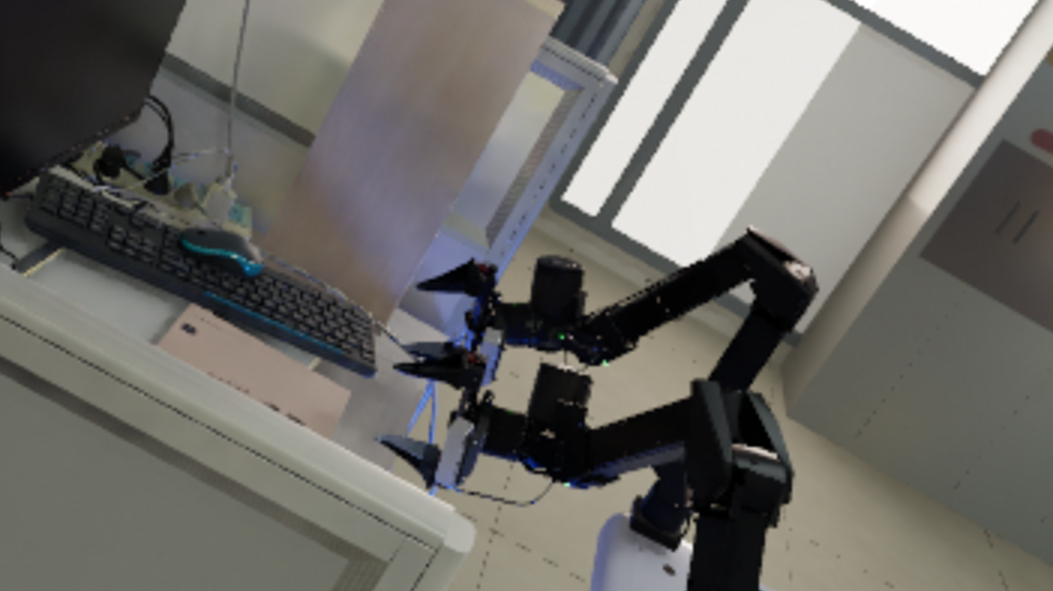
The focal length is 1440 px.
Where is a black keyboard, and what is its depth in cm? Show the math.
Position in the image: (94, 226)
Endpoints: (31, 198), (374, 349)
Apparent span = √((374 - 31)² + (349 - 198)²) = 375 px
Physical span ≈ 44.4 cm
Depth = focal length × physical span / apparent span = 1440 × 44.4 / 375 = 170.5 cm
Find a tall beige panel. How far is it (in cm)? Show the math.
Position in the image: (391, 175)
Endpoints: (339, 88), (476, 164)
Apparent span = √((476 - 339)² + (164 - 88)²) = 157 px
Physical span ≈ 20.5 cm
Depth = focal length × physical span / apparent span = 1440 × 20.5 / 157 = 188.0 cm
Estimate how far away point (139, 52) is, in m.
1.699
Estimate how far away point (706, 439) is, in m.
1.316
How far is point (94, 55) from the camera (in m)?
1.553
